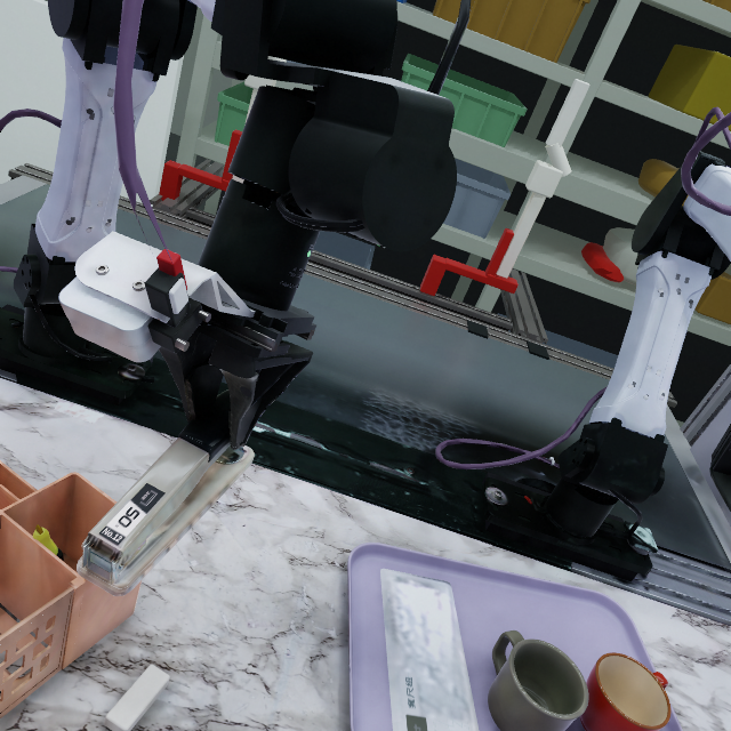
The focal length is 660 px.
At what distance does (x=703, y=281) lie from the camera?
2.300ft

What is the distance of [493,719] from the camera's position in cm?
53.8

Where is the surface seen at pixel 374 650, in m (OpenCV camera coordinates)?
(0.007, 0.241, 0.561)

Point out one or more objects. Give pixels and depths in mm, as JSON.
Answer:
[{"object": "white eraser", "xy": [152, 690], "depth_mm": 463}, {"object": "white package", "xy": [422, 634], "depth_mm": 586}, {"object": "grey-green cup", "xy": [543, 675], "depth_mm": 566}]

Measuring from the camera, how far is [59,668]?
46.1cm

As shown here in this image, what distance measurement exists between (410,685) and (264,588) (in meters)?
0.147

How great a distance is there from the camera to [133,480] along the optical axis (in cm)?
63.6

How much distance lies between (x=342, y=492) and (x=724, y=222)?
1.504 feet

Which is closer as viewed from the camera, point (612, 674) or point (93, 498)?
point (93, 498)

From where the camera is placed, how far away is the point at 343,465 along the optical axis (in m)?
0.760

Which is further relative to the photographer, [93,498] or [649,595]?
[649,595]

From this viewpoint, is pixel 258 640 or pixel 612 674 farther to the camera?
pixel 612 674

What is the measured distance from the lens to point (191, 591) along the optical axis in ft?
1.818

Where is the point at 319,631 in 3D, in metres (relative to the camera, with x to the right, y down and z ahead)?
(-0.039, 0.225, 0.562)

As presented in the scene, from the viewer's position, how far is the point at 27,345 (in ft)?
2.288

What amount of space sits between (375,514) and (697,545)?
0.454 meters

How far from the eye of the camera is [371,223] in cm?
29.1

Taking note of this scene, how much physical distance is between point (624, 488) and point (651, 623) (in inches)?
6.26
